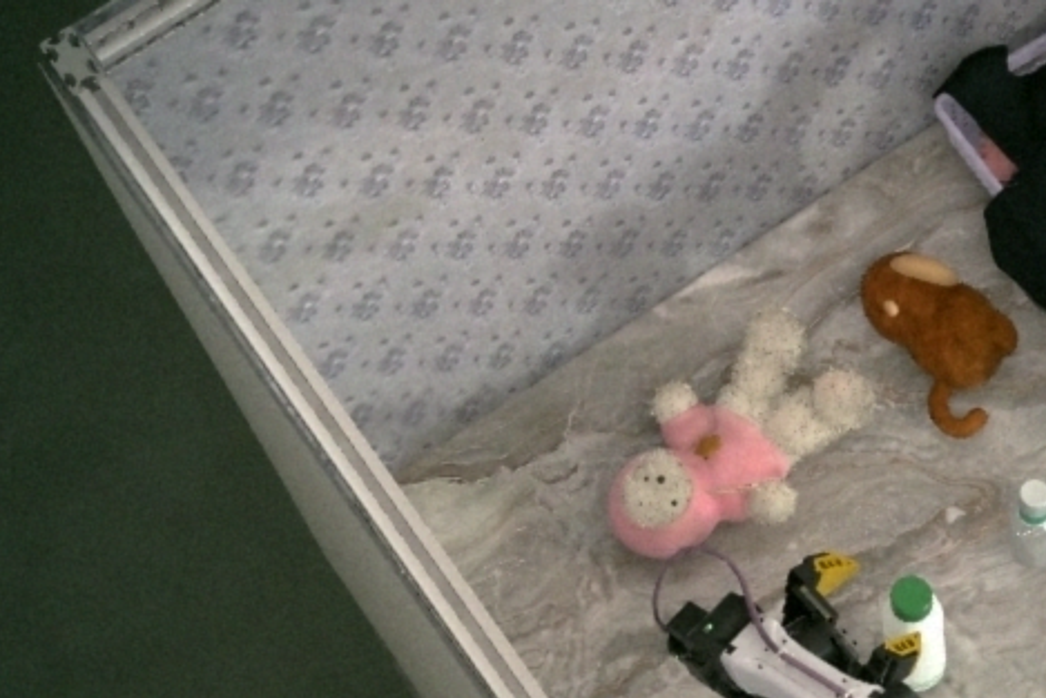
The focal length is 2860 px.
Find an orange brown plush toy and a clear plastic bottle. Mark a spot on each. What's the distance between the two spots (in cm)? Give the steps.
Orange brown plush toy: at (948, 313), depth ≈ 313.4 cm
Clear plastic bottle: at (1035, 543), depth ≈ 301.7 cm
Gap across the image ≈ 26.2 cm
Depth gap = 313.4 - 301.7 = 11.7 cm
Total distance = sqrt(gap across the image^2 + depth gap^2) = sqrt(26.2^2 + 11.7^2) = 28.7 cm
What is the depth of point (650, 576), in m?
3.139
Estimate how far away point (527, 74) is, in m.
2.748
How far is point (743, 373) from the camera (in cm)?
314.1
